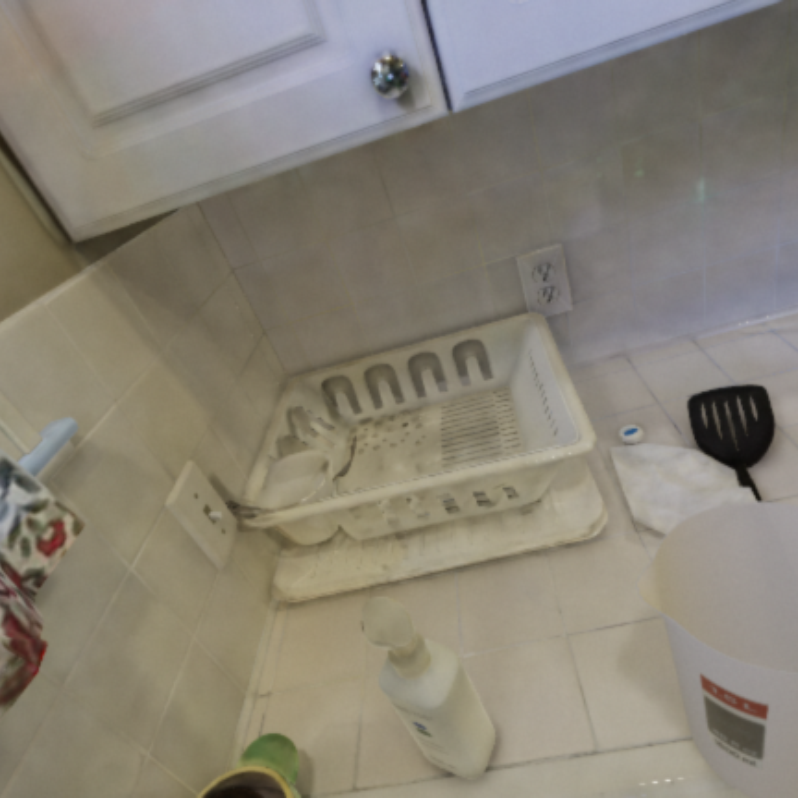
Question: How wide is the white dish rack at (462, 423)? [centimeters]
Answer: 44.9cm

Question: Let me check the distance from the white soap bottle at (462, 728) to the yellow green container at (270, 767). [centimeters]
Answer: 17.5cm

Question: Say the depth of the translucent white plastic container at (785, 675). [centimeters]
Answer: 28.8cm

